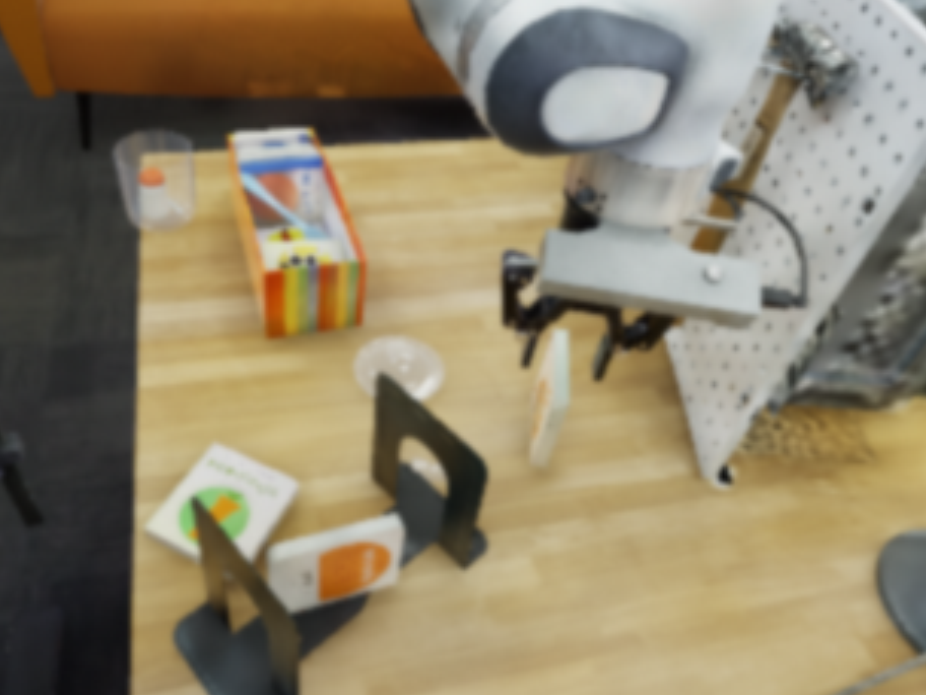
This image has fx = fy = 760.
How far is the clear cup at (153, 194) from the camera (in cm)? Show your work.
Real size ≈ 12.3 cm
Endpoints: (153, 131), (153, 230)
Apparent size = 230 - 131 = 99 px
Depth = focal length × real size / apparent size = 760 × 12.3 / 99 = 94.4 cm
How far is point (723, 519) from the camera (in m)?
0.695
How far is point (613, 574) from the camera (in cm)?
64.6
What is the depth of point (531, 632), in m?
0.604
